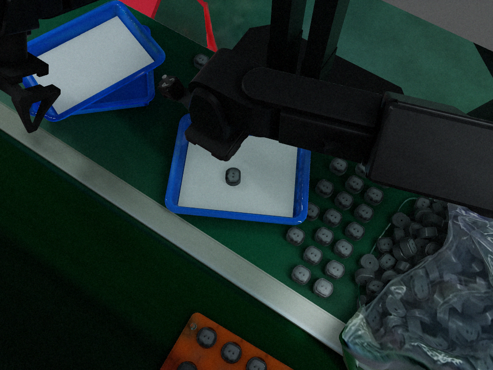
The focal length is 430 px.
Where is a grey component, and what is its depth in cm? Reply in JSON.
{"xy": [235, 172], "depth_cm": 68.0}
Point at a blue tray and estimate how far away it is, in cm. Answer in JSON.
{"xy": [175, 171], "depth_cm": 67.5}
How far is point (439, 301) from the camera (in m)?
0.552
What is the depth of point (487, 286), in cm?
54.2
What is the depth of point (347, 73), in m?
1.397
